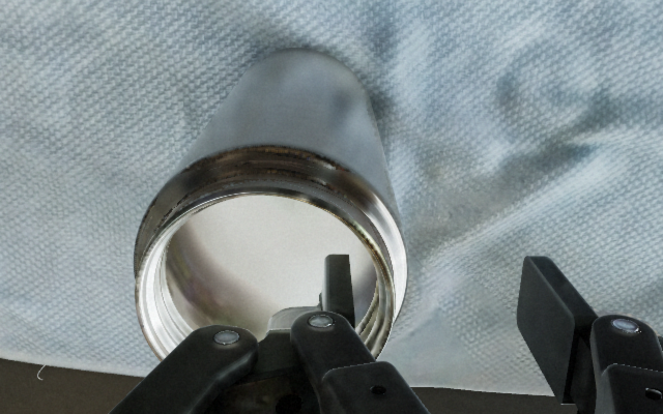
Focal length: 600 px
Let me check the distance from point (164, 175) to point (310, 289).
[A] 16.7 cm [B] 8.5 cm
A
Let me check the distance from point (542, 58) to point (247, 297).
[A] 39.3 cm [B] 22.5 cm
B
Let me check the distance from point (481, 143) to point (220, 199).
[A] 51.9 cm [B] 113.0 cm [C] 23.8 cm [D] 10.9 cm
C
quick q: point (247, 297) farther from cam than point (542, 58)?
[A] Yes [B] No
B
